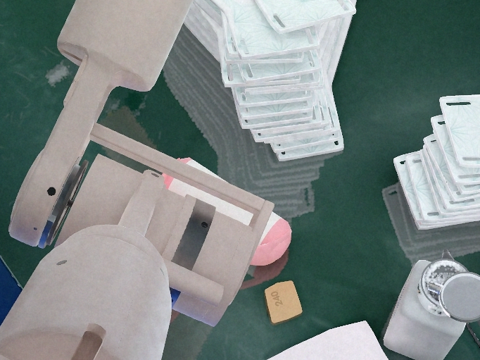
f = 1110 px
dist the tan sandpaper scrap at pixel (288, 302) to the grey bottle at pixel (422, 318) (m):
0.149
width of the tan sandpaper scrap at pixel (288, 302) (m):
0.029
sensor-to-grey bottle at pixel (422, 318) distance (m):
0.895
the tan sandpaper scrap at pixel (288, 302) camera distance (m):
1.004
